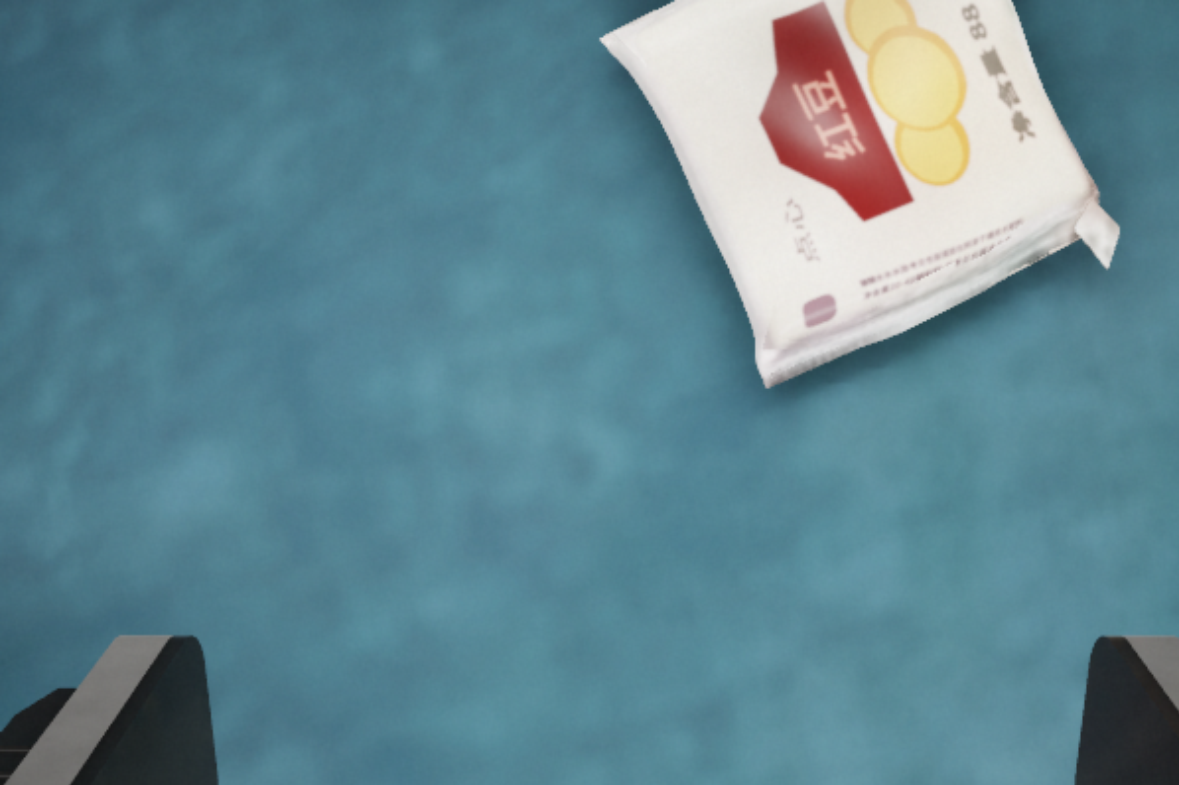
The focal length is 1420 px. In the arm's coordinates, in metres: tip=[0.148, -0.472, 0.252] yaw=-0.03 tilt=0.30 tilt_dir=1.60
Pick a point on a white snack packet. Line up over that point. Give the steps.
White snack packet: at (890, 109)
Where the gripper would land: (651, 521)
Offset right in the picture ≈ 0.055 m
Offset up in the picture ≈ 0.098 m
Picture right, in the arm's axes = (cos(yaw), sin(yaw)) = (cos(-0.03), sin(-0.03)) = (1.000, -0.030)
Picture up, in the arm's axes = (-sin(yaw), cos(yaw)) = (0.030, 1.000)
Move = offset right * picture right + offset up * picture up = 0.055 * (1.000, -0.030) + 0.098 * (0.030, 1.000) = (0.058, 0.096) m
Target = tip + move = (0.148, -0.472) + (0.058, 0.096) = (0.206, -0.376) m
Distance to move = sqrt(0.058^2 + 0.096^2) = 0.112 m
Lined up before the move (within 0.02 m)? 0.112 >= 0.02, so no
